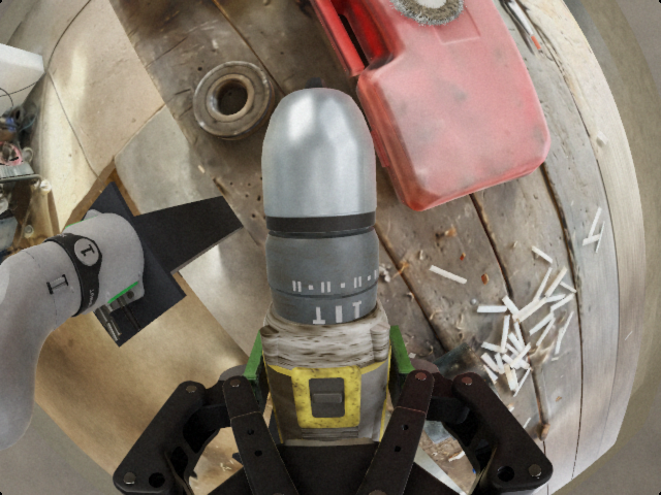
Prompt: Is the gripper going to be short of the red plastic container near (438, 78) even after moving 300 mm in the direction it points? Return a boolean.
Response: false

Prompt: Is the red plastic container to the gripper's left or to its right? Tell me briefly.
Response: The red plastic container? right.

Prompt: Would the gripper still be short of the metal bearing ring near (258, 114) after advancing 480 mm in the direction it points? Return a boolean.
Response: false

